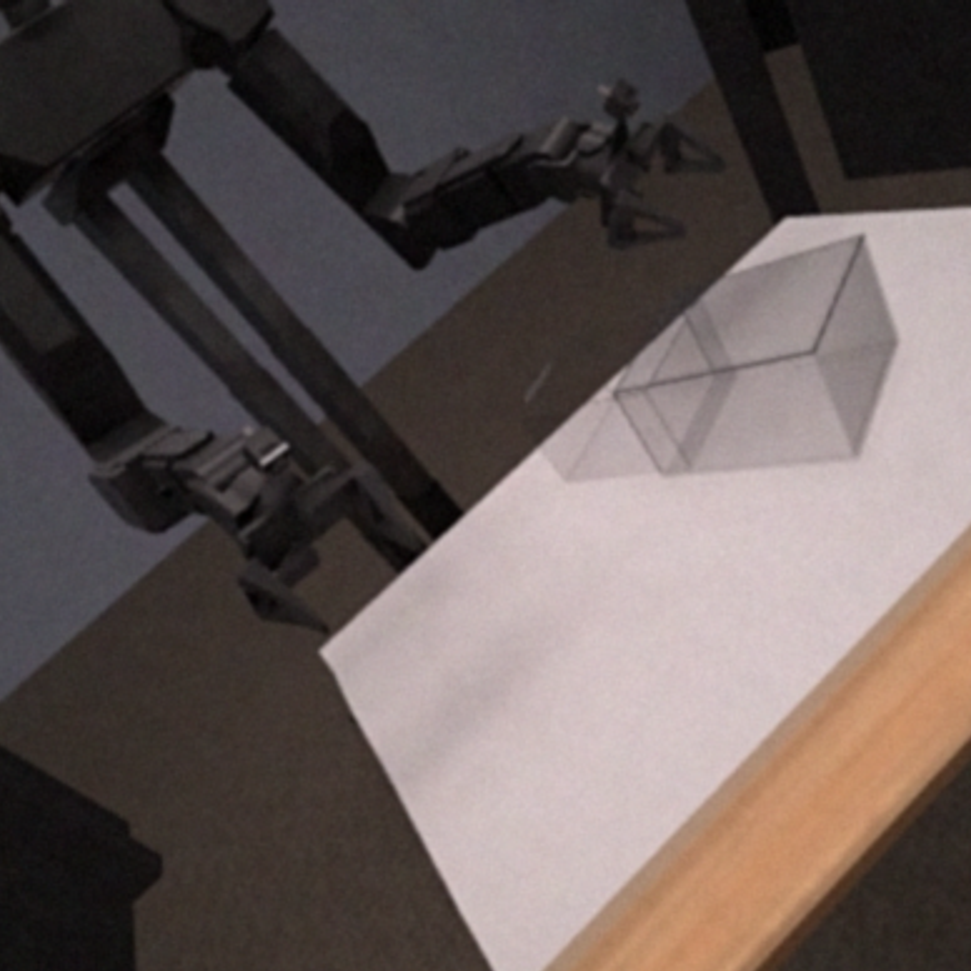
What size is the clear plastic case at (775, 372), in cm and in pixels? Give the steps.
True size ≈ 24.2 cm
Opposite edges: (628, 418), (897, 335)
Apparent size = √((897 − 628)² + (418 − 335)²) = 282 px
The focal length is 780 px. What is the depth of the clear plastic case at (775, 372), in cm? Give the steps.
Distance from the camera = focal length × true size / apparent size = 780 × 24.2 / 282 = 66.9 cm
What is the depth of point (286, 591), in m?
0.60
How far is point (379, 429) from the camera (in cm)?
126.4
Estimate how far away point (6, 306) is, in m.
0.82
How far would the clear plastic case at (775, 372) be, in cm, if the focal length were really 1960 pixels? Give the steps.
Distance from the camera = focal length × true size / apparent size = 1960 × 24.2 / 282 = 168.2 cm
